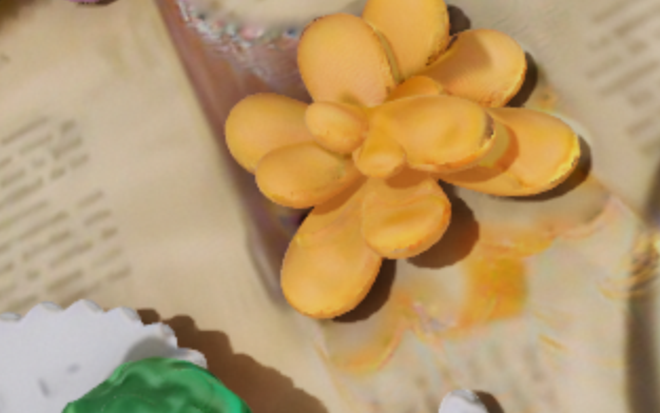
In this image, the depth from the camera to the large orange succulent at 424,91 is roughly 20 cm.
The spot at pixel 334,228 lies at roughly 21 cm from the camera.
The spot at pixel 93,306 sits 20 cm from the camera.
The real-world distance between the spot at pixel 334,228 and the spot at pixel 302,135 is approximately 2 cm.
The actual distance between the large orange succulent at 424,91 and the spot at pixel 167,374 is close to 6 cm.
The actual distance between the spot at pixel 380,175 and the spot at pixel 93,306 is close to 5 cm.
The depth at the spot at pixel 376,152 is 19 cm.
